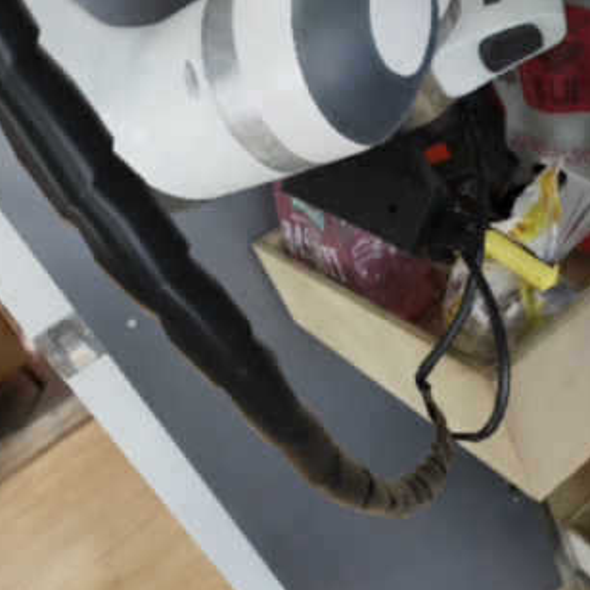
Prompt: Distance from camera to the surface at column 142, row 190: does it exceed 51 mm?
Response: Yes.

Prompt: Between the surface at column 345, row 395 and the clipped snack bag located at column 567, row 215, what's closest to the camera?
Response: The clipped snack bag located at column 567, row 215.

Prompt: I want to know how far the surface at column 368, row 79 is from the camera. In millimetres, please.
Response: 233 mm.

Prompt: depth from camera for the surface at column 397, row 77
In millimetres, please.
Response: 240 mm.

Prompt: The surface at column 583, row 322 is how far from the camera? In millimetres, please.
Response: 341 mm.

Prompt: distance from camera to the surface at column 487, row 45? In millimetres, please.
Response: 321 mm.

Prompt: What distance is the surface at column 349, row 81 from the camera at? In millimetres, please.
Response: 230 mm.

